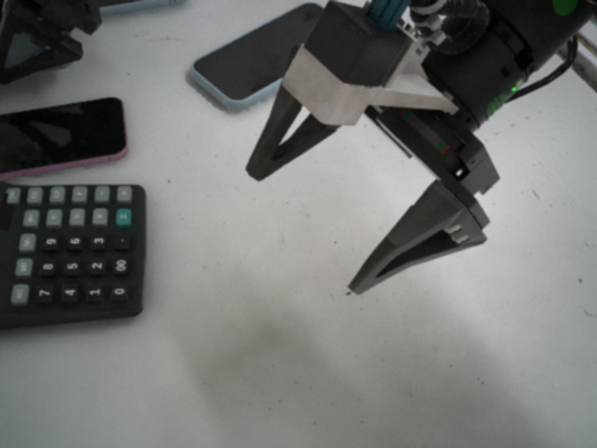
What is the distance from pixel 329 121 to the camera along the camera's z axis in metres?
0.326

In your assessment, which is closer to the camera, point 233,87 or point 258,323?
point 258,323

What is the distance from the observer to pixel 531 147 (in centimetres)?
60.6

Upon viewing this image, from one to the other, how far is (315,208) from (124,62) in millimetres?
249

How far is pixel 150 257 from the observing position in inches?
21.60

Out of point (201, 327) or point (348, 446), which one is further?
point (201, 327)

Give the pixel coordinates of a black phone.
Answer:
(66, 133)

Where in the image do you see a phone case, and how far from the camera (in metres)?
(257,96), 0.641 metres

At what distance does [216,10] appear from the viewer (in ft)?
2.410

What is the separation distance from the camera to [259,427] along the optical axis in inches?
18.24

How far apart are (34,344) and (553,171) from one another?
0.409 m

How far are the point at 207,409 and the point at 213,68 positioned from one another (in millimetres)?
319

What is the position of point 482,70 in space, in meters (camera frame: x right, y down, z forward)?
(0.095, -0.079, 0.381)

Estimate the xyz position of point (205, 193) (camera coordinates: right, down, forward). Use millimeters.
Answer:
(-73, -24, 586)

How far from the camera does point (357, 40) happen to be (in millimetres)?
309

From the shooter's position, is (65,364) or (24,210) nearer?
(65,364)

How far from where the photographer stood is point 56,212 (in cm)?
54.8

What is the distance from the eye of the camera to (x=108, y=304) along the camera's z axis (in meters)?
0.508

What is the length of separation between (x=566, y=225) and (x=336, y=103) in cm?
30.2

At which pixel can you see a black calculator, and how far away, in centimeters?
[36,258], 52.5 centimeters
